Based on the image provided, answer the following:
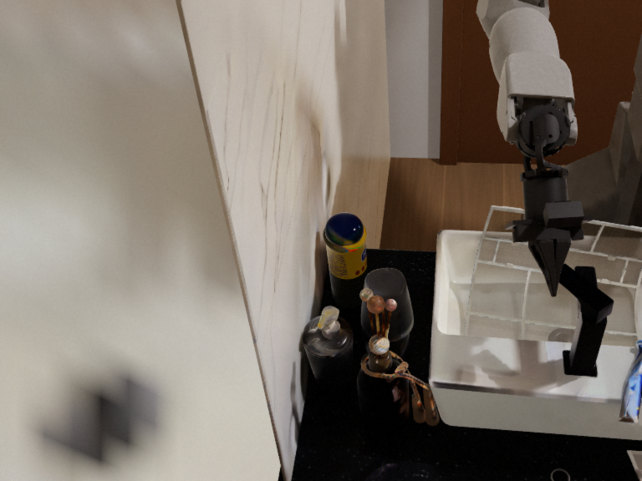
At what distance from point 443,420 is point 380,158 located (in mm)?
1361

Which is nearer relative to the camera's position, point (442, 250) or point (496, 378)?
point (496, 378)

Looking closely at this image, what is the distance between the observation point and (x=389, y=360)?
117.2 centimetres

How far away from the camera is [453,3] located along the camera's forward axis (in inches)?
92.84

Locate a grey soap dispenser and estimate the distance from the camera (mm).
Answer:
(332, 375), 1277 mm

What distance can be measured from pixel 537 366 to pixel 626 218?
807 mm

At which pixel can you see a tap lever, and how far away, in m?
[586,294], 1.063 m

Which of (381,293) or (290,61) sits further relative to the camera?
(381,293)

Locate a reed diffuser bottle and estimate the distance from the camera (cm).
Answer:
(390, 402), 119.8 cm

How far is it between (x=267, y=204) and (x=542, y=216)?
36.8 centimetres

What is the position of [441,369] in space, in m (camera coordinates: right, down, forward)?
(0.176, 0.188, 1.176)

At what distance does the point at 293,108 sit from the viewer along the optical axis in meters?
1.080

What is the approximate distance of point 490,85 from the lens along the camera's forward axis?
8.438 ft

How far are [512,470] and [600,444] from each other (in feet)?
0.467

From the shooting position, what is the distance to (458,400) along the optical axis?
46.87 inches

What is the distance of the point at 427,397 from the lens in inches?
47.66

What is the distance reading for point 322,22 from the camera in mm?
1282

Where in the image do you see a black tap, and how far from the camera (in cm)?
(581, 348), 111.0 cm

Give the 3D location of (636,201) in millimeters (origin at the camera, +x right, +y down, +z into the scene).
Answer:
(689, -85, 1766)

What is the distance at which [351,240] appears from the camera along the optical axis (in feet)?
4.295

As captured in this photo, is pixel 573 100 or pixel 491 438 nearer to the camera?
pixel 573 100
